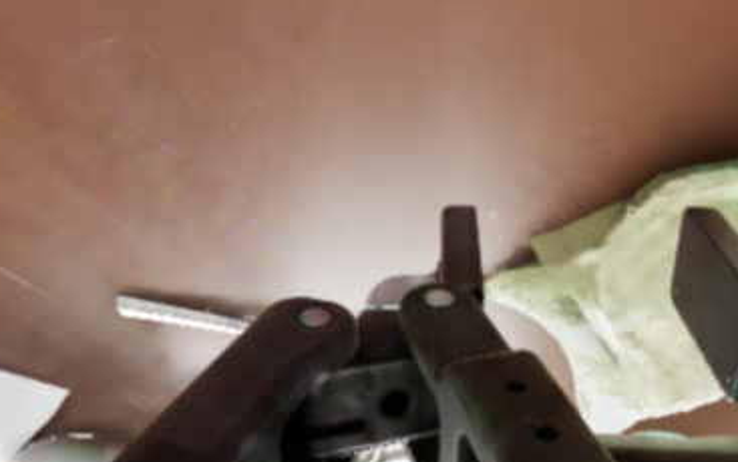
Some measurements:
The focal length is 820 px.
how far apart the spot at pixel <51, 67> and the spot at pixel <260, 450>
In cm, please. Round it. About 25 cm apart.
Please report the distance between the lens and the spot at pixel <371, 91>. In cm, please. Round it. I'd estimate 31 cm.
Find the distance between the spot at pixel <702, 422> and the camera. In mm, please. It's 476 mm away.
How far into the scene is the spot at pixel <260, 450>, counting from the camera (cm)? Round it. Roughly 10 cm from the viewpoint.
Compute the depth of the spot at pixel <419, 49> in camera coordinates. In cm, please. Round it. The camera is 29 cm from the spot at pixel <419, 49>.
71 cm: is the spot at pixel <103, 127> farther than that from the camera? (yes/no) No
